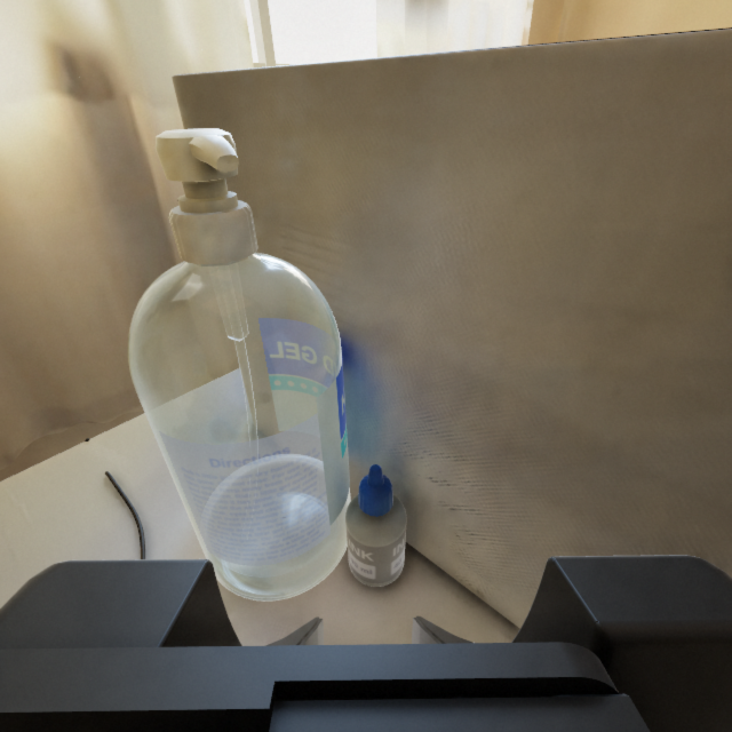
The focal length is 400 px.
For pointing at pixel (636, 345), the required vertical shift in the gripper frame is up.
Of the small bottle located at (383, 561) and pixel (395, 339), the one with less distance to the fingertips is the small bottle located at (383, 561).
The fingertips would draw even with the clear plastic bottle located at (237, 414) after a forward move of 4.0 cm.
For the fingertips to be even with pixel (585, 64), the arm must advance 1.4 cm.
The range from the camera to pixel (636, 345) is 12.3 cm.
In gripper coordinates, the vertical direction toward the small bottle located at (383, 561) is down.
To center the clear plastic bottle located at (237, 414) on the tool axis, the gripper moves 5.1 cm left and 6.3 cm up.
